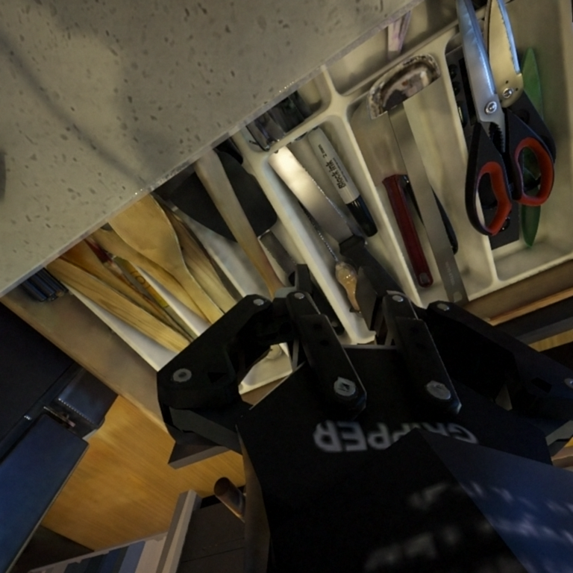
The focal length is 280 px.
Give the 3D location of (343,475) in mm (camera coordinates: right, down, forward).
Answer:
(12, 41, 61)

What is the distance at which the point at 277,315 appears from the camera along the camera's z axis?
0.122 m

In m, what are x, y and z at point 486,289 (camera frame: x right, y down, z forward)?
(0.251, 0.003, 0.352)

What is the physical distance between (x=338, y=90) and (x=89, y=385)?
1.654ft

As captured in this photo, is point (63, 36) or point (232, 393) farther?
point (63, 36)

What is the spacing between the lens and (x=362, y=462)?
0.064m

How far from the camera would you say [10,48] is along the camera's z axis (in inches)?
6.09

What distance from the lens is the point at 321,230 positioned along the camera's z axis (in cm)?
36.1

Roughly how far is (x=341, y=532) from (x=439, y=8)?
0.387 metres

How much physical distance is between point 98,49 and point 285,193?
20.7cm

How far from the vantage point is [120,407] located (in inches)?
66.06

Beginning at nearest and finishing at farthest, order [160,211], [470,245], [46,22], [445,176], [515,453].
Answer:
1. [515,453]
2. [46,22]
3. [160,211]
4. [445,176]
5. [470,245]

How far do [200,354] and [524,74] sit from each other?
382 mm

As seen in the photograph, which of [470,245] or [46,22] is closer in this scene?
[46,22]

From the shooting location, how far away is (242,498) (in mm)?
712

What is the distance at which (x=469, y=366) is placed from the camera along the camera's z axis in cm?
11.2

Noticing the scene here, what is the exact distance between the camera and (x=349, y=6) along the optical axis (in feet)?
0.476

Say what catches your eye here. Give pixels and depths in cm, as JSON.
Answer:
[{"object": "black handled knife", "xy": [296, 171], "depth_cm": 31.1}, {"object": "scissors", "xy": [484, 94], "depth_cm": 24.8}, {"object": "brown wooden utensil", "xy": [101, 261], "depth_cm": 32.7}, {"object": "marker", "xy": [356, 202], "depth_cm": 32.6}]
